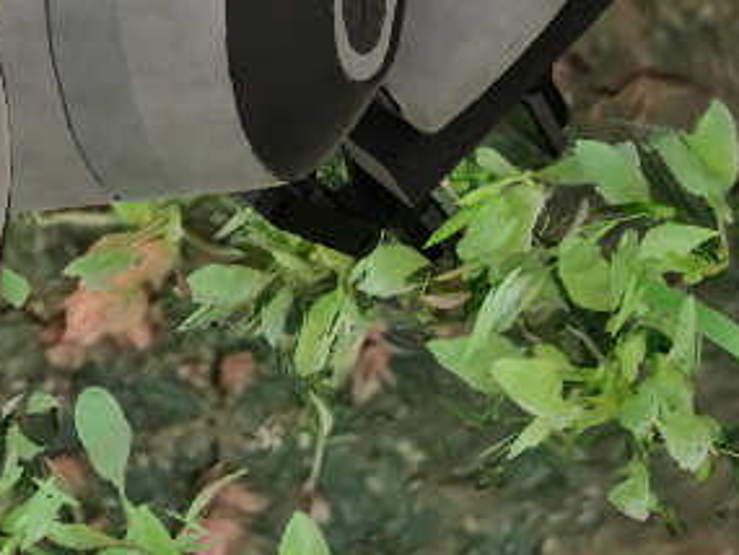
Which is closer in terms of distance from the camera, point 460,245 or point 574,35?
point 574,35

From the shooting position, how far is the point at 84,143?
119.6 cm

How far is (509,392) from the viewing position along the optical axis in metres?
1.426

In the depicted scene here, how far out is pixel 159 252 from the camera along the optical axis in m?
1.516

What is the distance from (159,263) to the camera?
1.515 m

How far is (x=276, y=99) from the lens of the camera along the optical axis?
118.4 cm

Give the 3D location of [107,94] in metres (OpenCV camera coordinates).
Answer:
(-0.066, -0.046, 1.186)

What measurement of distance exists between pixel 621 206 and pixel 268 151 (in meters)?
0.261

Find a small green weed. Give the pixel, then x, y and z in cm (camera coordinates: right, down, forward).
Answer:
(94, 416), at (-8.5, 4.3, 146.6)

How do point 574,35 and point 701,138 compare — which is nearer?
point 574,35

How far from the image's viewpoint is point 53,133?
47.07 inches

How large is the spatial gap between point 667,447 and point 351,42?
245mm

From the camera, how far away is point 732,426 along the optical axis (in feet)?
4.715

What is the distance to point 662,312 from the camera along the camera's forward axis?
144.2cm

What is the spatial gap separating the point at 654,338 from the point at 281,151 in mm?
271

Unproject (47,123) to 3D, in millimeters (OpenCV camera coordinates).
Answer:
(-81, -39, 1194)

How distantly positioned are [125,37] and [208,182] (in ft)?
0.162
